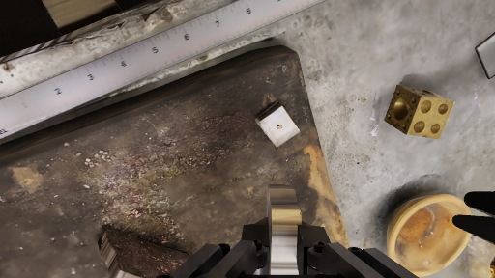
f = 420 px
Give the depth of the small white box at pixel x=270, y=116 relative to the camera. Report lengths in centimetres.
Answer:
31.6
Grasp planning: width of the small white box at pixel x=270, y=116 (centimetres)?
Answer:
2.3
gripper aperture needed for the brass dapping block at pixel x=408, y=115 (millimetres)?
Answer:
51
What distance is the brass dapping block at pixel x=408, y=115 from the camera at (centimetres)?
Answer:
36.0
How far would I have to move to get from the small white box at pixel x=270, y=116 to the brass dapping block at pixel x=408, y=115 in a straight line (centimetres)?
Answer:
13.0
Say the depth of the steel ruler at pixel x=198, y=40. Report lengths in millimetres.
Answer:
315
